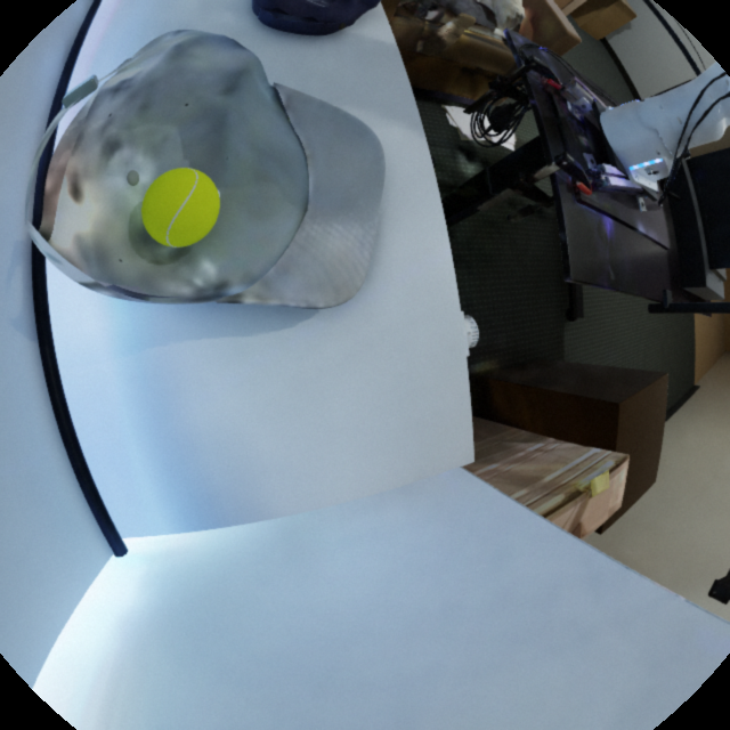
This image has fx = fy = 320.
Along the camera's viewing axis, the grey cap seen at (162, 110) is 6.4 inches out.
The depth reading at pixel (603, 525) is 26.7 inches.
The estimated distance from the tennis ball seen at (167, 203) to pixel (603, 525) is 45.0 inches.
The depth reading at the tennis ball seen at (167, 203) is 6.8 inches.
